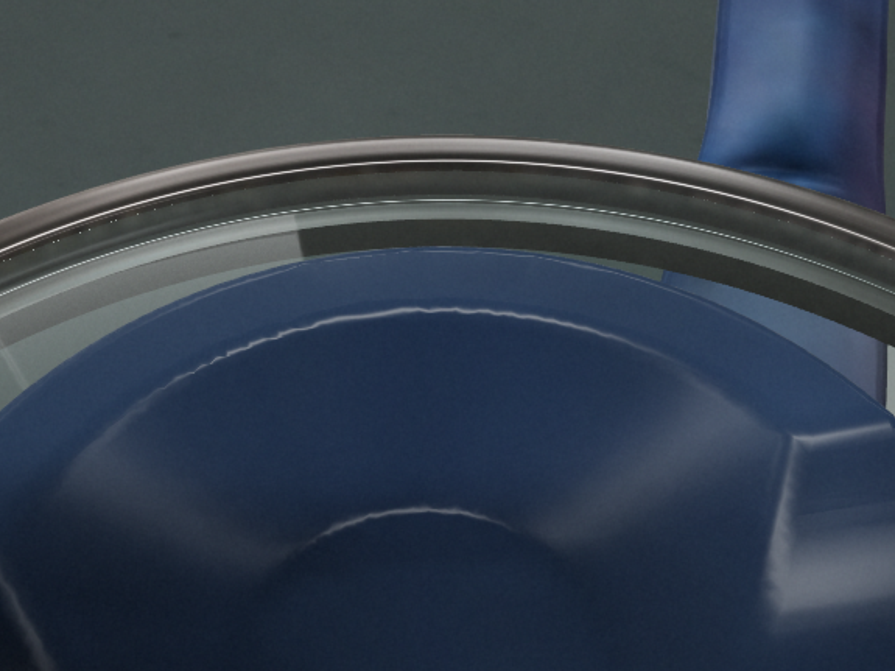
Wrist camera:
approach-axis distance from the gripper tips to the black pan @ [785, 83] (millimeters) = 171
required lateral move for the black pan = right
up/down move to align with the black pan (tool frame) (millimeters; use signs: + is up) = 19
